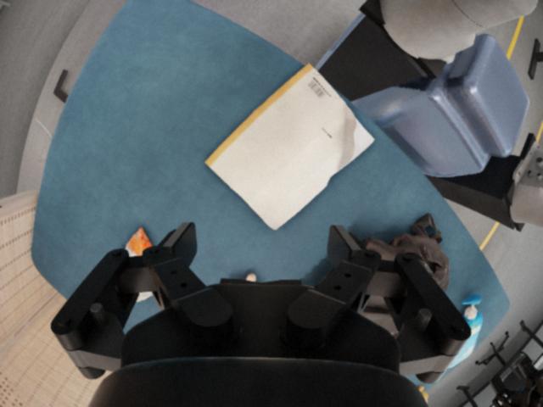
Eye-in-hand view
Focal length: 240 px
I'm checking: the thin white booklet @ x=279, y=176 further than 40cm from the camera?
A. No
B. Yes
A
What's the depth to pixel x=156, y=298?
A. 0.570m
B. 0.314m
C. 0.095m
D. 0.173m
C
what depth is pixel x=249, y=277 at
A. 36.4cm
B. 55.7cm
A
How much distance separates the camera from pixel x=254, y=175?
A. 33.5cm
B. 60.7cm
A
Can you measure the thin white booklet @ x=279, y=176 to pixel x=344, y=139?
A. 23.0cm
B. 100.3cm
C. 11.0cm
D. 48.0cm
C
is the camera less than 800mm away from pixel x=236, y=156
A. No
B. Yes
B
